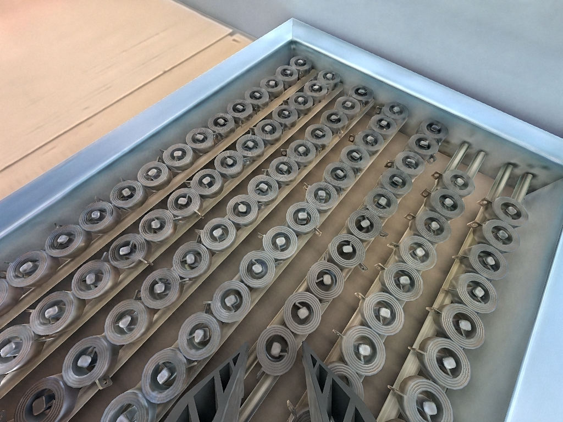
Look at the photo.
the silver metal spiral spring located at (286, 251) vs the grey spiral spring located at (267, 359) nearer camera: the grey spiral spring
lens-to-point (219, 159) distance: 6.2in
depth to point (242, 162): 6.1in
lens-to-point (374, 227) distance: 5.3in
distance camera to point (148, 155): 6.4in
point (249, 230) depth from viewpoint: 5.6in
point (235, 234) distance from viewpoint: 5.2in
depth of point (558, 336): 3.9in
